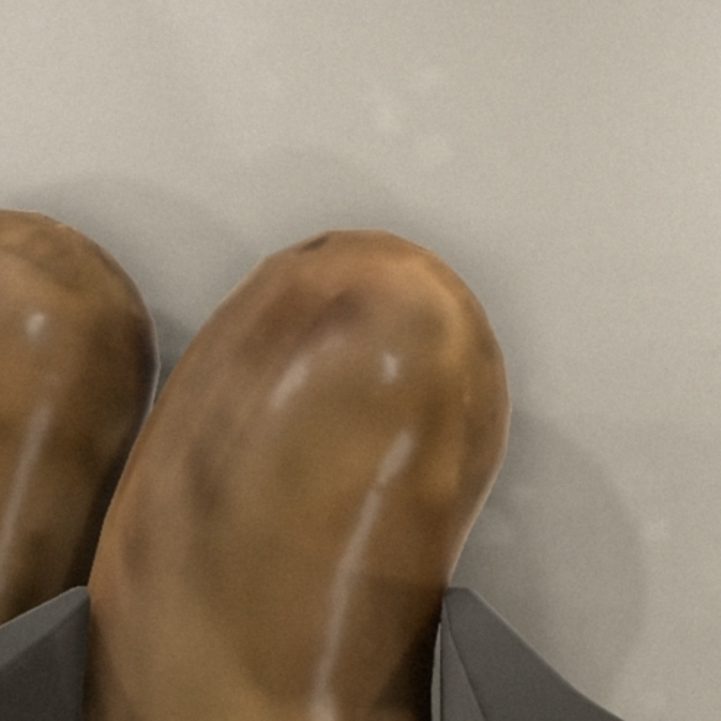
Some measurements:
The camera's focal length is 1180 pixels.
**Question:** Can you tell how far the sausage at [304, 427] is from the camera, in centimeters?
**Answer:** 9.9

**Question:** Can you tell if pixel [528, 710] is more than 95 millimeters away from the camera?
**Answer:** no

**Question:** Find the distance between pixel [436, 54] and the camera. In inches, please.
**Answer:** 5.9

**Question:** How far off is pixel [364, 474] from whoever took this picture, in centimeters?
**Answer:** 9.9

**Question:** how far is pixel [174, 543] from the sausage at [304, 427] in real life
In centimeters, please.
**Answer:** 1.5

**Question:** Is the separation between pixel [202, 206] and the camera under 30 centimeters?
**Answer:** yes

